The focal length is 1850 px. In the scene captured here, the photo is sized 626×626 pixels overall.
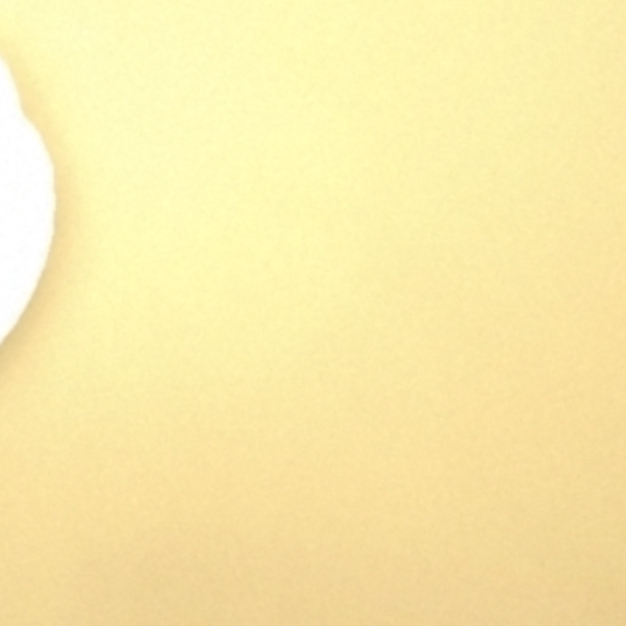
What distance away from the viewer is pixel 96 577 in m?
0.265

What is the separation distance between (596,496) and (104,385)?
76mm

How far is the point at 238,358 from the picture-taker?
276 mm

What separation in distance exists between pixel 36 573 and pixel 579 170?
10.5 cm

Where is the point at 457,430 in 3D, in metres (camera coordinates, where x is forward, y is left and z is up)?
(0.279, -0.022, -0.018)

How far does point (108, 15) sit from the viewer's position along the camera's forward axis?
286mm

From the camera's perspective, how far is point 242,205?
282 millimetres

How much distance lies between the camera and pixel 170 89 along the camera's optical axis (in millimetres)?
284

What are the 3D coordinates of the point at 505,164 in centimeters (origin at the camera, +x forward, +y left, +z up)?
(29.1, -3.0, 2.3)

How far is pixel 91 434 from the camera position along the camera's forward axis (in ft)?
0.884

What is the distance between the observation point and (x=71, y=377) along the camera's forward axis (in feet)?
0.889

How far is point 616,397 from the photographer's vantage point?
284 mm

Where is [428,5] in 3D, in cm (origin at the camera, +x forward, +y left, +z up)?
(29.5, -1.8, 4.9)

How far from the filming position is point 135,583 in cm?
26.5

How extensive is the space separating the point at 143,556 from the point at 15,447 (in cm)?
2.5

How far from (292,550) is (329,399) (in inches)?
0.92
